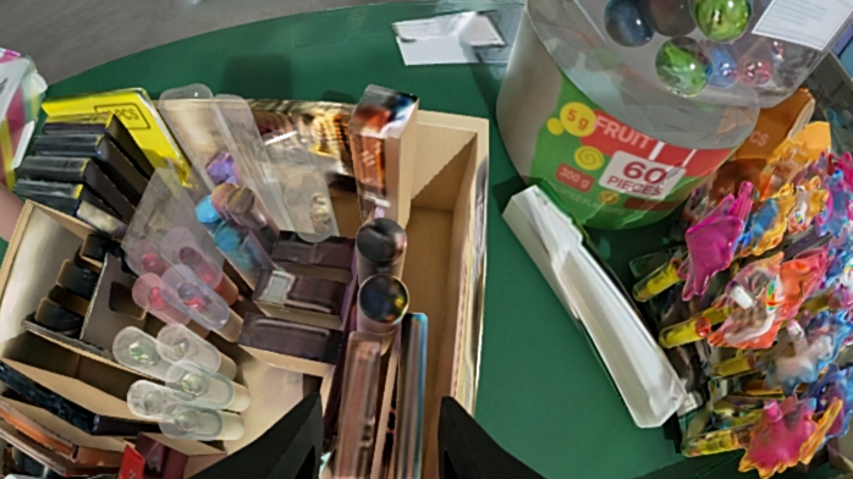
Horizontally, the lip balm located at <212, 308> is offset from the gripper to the left.
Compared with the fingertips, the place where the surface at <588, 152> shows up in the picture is higher.
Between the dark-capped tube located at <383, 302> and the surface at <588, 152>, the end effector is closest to the dark-capped tube located at <383, 302>.
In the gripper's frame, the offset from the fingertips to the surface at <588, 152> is 0.115 m right, 0.054 m up and 0.146 m forward.
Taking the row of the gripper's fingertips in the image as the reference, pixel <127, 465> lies below it.
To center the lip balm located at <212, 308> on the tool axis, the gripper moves 0.085 m left and 0.016 m down.
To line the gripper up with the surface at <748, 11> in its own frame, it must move 0.133 m up.
